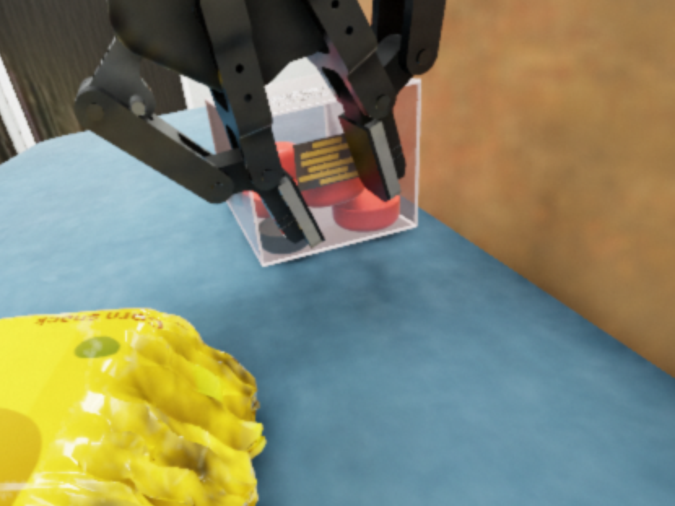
Of the point at <332, 467> and the point at <508, 173>, the one farther from the camera is the point at <508, 173>.
Of the point at <581, 466> and the point at <230, 186>, the one farther from the camera is the point at <230, 186>.
Of the point at <614, 430> and the point at <581, 335>, the one farther from the camera is the point at <581, 335>.
The range from the camera to the point at <587, 98> is 0.138 meters.
Measured point to point, the point at <508, 173> and the point at <581, 335> are 0.062 meters apart.
Taking depth into account, the point at <581, 466> and the point at <230, 186> are 0.121 meters apart.
The actual distance between the point at <614, 430> and the point at <332, 467> is close to 0.069 meters.
